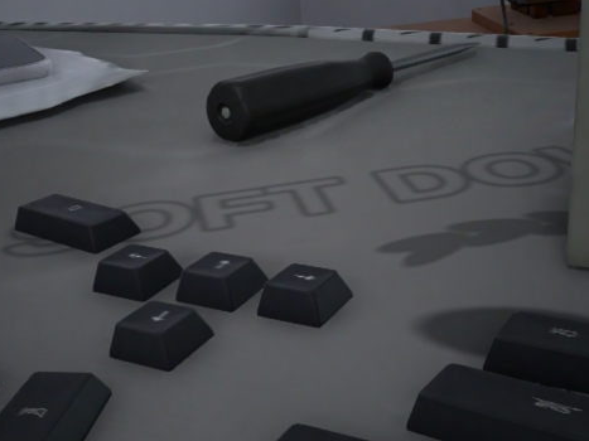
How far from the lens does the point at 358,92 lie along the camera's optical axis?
391mm

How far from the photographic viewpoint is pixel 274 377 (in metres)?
0.204

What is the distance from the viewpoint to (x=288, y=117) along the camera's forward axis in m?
0.360

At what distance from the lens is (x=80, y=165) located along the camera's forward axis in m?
0.344

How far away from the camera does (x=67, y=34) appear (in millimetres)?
591

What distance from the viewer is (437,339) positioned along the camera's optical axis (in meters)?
0.214

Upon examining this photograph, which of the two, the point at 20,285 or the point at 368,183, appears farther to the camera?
the point at 368,183

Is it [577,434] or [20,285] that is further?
[20,285]

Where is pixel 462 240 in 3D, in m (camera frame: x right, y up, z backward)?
(0.044, -0.005, -0.261)

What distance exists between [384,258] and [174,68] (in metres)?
0.248

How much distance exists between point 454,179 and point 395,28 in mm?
1008

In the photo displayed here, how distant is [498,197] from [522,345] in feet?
0.325

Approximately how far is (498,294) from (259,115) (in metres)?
0.140

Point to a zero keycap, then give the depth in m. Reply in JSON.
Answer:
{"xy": [95, 227], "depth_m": 0.270}

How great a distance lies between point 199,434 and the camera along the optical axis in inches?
7.37

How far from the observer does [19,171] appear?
1.125 feet

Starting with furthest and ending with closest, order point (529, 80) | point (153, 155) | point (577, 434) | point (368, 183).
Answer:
point (529, 80), point (153, 155), point (368, 183), point (577, 434)

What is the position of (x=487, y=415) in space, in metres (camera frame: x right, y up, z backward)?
(0.033, -0.034, -0.173)

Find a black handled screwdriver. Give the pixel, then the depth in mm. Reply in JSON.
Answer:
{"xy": [268, 110], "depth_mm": 348}
